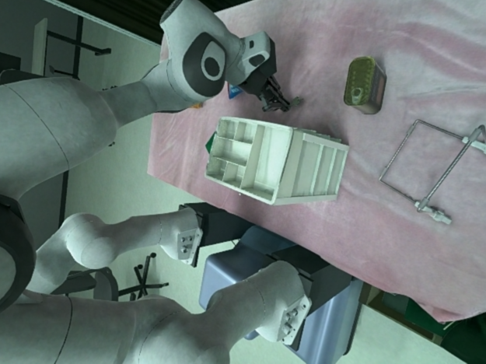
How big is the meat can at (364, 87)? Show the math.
Actual size: about 11.2 cm
Edge pixels: (360, 112), (370, 56)
Size in pixels = sqrt((370 - 360)^2 + (112 - 56)^2) = 57 px
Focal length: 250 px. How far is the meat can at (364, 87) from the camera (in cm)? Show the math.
Distance = focal length * actual size / size in pixels = 250 * 11.2 / 57 = 49.1 cm
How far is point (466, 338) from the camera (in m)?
0.789
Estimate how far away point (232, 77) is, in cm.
54.1
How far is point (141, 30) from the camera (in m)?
1.306
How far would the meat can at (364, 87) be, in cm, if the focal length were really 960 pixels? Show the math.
Distance = focal length * actual size / size in pixels = 960 * 11.2 / 57 = 188.6 cm
